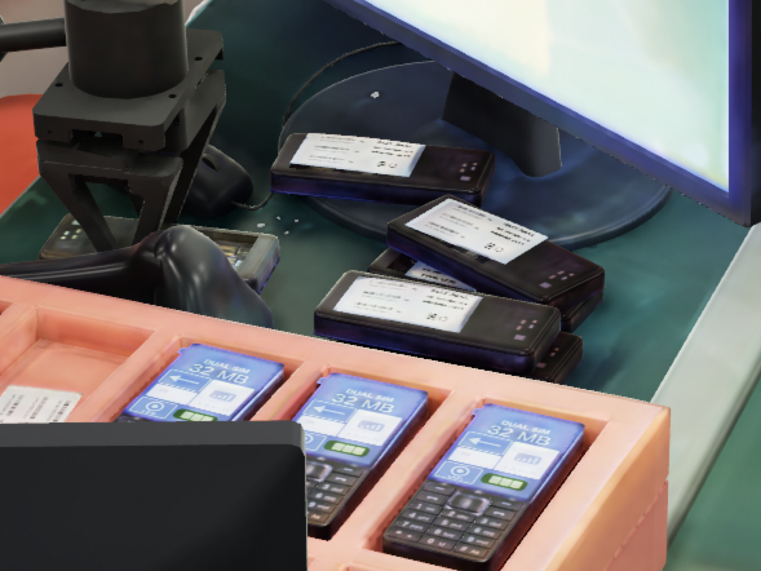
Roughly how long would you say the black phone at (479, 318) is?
0.11 metres
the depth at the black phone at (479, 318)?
1.62 metres
